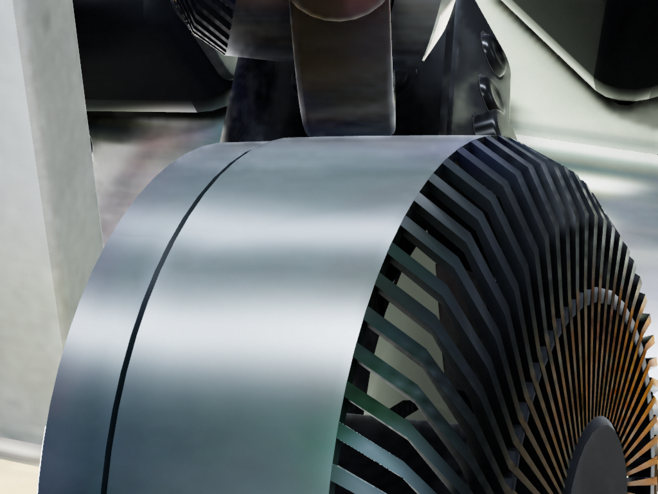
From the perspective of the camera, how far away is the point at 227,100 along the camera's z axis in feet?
3.40

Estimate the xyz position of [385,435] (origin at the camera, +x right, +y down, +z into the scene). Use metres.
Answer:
(0.014, 0.046, 0.552)

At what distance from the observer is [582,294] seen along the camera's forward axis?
53.0 cm

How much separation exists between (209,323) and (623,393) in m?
0.12

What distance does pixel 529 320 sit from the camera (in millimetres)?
505

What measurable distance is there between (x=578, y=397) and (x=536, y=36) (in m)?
0.57

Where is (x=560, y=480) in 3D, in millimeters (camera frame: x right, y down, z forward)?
(53, 53, 518)

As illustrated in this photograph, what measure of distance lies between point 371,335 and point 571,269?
11.1 cm

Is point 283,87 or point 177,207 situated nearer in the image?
point 177,207

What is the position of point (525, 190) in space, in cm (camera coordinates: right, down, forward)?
(4.5, -1.3, 52.3)

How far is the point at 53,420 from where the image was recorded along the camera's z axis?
19.94 inches

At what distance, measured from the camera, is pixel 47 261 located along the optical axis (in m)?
0.81

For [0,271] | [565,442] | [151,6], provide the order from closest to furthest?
[565,442] → [0,271] → [151,6]

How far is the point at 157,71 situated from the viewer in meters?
1.02

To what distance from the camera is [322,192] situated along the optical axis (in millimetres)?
516

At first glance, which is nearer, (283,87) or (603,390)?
(603,390)

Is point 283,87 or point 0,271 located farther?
point 283,87

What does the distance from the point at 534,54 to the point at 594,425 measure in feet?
1.81

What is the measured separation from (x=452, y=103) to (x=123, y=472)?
1.483 ft

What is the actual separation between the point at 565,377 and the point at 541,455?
23 mm

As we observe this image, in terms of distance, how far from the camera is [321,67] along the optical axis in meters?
0.81

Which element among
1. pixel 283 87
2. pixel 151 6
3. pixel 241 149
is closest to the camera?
pixel 241 149

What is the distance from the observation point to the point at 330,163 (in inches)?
20.85
